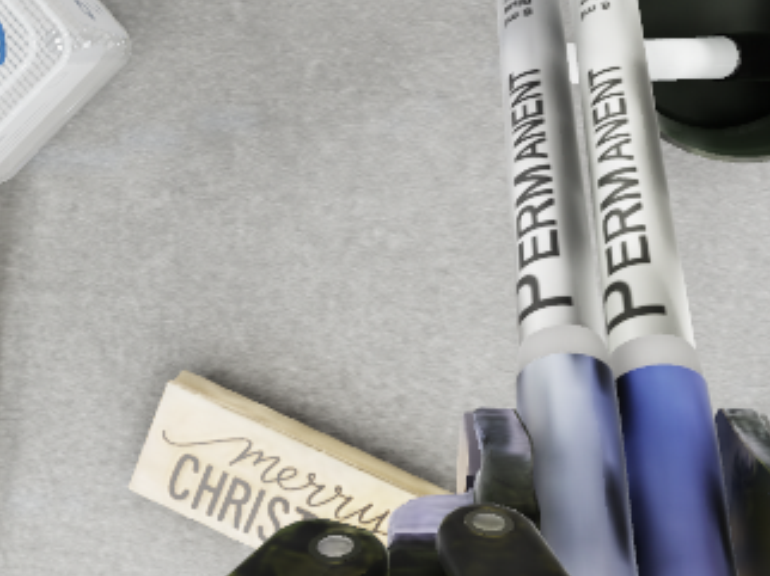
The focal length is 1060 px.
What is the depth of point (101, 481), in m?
0.466
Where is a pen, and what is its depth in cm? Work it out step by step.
Position in the image: (534, 17)
Opposite edges: (507, 157), (580, 153)
Apparent size = sqrt((580 - 507)^2 + (157 - 153)^2) = 73 px
True size: about 1.4 cm
Depth = focal length * true size / apparent size = 1060 * 1.4 / 73 = 20.3 cm
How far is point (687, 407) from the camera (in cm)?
16.4
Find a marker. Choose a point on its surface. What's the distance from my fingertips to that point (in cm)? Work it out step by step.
Where the fingertips would meet: pixel (612, 465), depth: about 17.3 cm
Marker: pixel (680, 543), depth: about 15.2 cm
Forward = object depth - fingertip depth = 15.2 - 17.3 = -2.1 cm
Right of the fingertips: about 0.5 cm
Down from the fingertips: about 0.8 cm
Straight-line distance = sqrt(forward^2 + right^2 + down^2) = sqrt((-2.1)^2 + 0.5^2 + 0.8^2) = 2.3 cm
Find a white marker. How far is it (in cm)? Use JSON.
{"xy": [701, 53], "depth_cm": 30.0}
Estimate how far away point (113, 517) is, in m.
0.469
